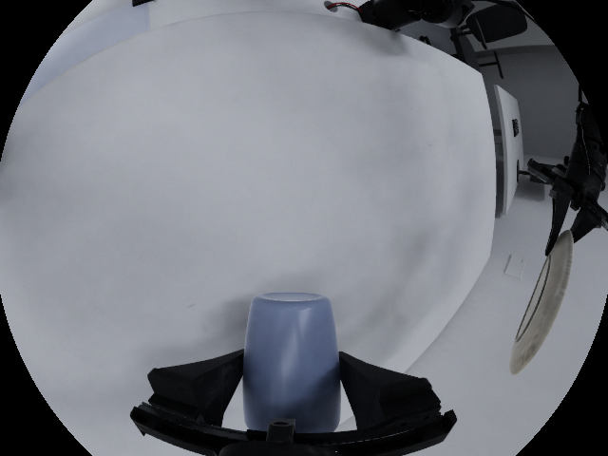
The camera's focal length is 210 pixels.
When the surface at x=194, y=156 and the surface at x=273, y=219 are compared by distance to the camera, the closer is the surface at x=194, y=156.
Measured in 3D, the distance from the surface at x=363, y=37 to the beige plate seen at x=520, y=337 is 16.7 in.
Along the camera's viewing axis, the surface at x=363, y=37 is 7.8 in out.
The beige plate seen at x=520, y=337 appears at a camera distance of 5.2 in.
